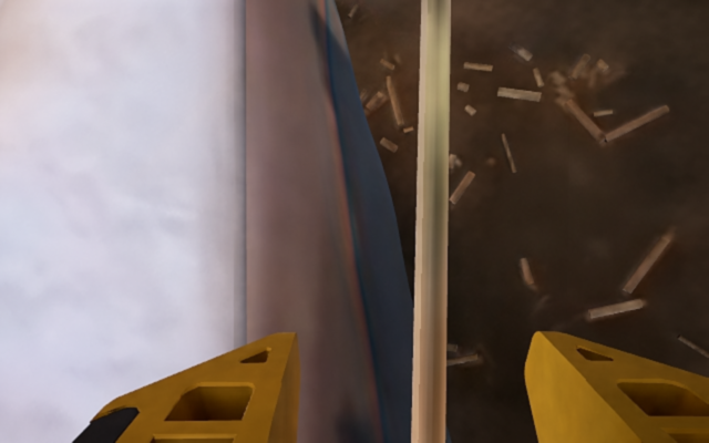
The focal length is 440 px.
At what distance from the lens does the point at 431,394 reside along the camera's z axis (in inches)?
4.17

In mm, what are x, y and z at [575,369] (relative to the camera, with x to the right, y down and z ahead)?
(37, 25, 75)

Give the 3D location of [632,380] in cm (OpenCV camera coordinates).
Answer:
(4.5, 2.6, 7.2)

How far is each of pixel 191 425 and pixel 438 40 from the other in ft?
0.34

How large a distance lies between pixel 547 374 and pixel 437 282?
3.2cm

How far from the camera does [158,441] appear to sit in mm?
59

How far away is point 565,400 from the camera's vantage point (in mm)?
79

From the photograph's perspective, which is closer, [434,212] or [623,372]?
[623,372]

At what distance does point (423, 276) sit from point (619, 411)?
2.07 inches

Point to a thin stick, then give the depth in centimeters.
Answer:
(427, 206), 11.1 centimeters

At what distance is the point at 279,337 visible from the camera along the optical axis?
88 mm

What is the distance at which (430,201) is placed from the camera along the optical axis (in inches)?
4.37

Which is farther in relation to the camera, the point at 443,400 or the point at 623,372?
the point at 443,400

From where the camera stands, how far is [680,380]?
71 millimetres

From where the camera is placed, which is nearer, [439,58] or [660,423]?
[660,423]

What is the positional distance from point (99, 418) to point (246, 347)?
2.6cm

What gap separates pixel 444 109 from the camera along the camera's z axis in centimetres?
11.4

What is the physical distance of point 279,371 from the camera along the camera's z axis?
7.4cm
